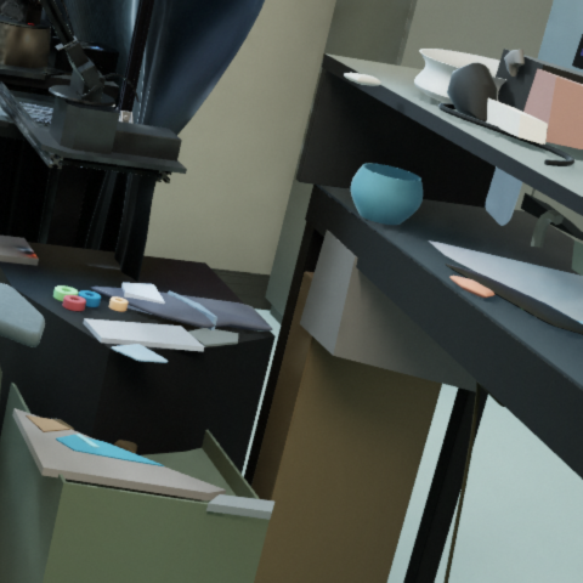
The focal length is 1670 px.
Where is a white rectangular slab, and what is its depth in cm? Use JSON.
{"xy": [167, 333], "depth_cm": 250.0}
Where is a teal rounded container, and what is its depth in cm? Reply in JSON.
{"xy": [390, 199], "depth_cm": 250.1}
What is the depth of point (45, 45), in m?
2.959
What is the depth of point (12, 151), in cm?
353.9
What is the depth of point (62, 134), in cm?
247.4
